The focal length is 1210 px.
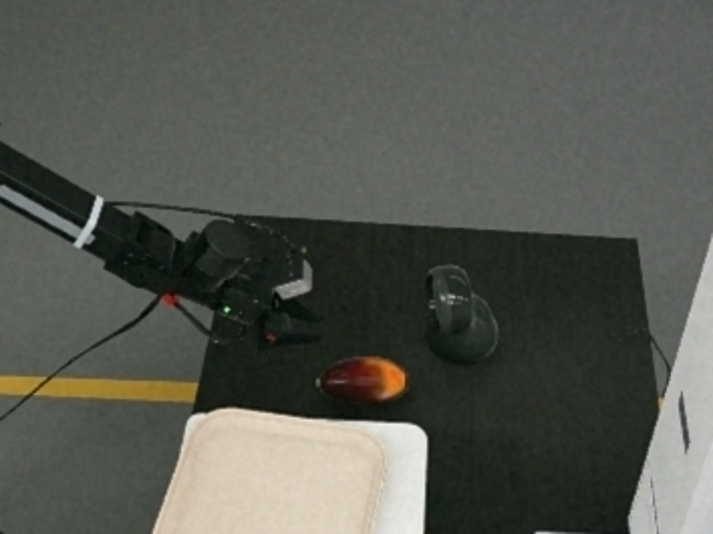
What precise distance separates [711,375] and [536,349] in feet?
2.25

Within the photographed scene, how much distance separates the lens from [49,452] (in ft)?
9.05

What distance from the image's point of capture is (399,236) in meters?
1.94

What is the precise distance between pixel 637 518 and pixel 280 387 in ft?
1.83

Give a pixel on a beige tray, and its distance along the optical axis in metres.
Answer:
(240,476), 1.464 metres

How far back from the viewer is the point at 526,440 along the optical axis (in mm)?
1642

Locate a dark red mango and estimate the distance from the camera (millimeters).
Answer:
[347, 375], 1648 millimeters

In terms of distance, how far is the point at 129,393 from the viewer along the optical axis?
2886 mm

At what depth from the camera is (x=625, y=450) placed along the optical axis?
1630 millimetres

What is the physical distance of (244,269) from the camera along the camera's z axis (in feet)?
6.17

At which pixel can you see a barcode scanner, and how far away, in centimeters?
(472,333), 169.4 centimeters

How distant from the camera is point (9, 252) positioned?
10.615ft

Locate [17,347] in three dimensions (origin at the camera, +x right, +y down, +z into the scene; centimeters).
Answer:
(-82.4, 19.7, 299.1)

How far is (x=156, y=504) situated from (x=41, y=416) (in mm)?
383

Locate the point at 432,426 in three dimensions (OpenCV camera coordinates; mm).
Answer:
(104, 220, 1658)

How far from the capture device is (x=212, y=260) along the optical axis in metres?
1.48

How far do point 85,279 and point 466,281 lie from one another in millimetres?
1736

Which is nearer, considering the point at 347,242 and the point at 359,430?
the point at 359,430
